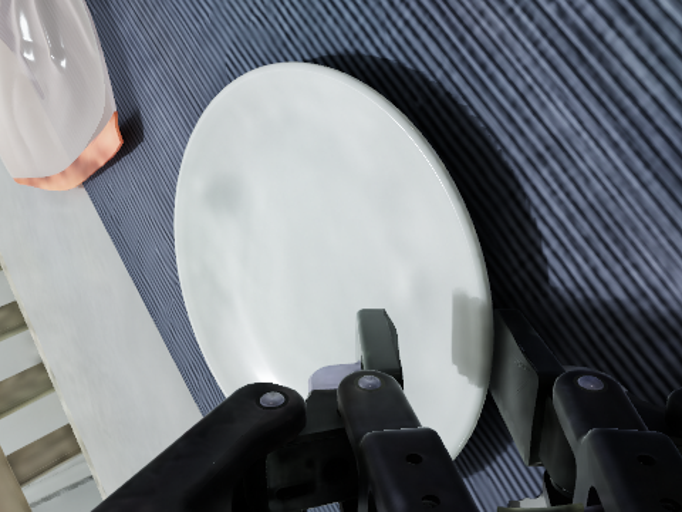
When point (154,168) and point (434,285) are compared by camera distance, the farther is point (154,168).
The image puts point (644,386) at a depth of 149mm.
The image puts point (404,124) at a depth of 162mm.
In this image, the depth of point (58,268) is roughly 384mm.
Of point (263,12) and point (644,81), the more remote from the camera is point (263,12).
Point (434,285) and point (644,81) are 70mm apart.
